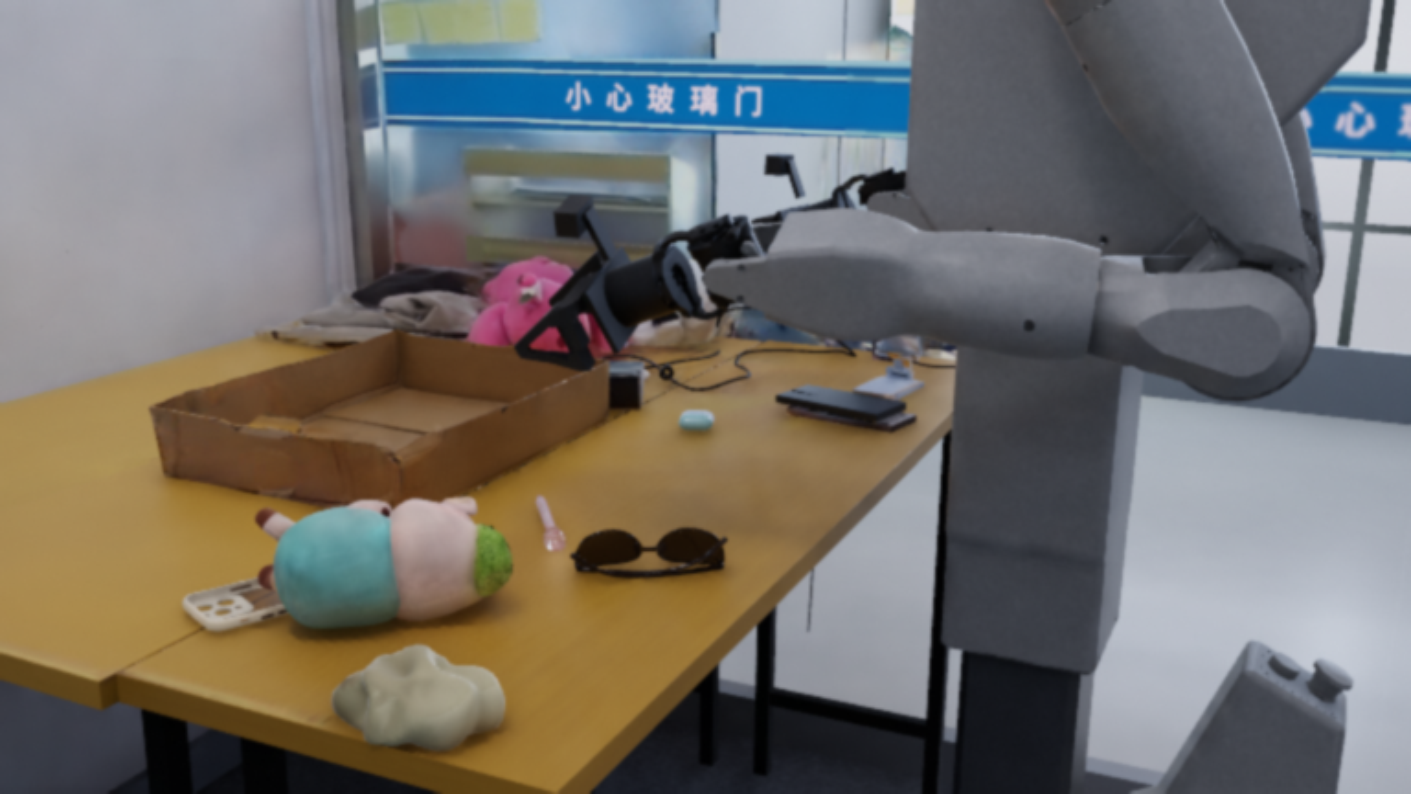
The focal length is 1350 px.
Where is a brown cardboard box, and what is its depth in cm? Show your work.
Position in the image: (410, 407)
Edges: (195, 481), (609, 360)
Apparent span = √((609 - 195)² + (481 - 360)²) = 431 px
Real span ≈ 53.4 cm
Depth = focal length · real span / apparent span = 1350 · 53.4 / 431 = 167.3 cm
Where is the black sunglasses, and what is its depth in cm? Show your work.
Position in the image: (699, 543)
Edges: (569, 555), (723, 551)
Apparent span = √((723 - 569)² + (555 - 551)²) = 154 px
Real span ≈ 14.7 cm
Depth = focal length · real span / apparent span = 1350 · 14.7 / 154 = 128.9 cm
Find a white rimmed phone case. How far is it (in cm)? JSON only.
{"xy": [250, 594], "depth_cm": 120.4}
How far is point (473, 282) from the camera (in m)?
2.402
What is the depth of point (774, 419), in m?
1.800
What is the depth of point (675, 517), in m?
1.422
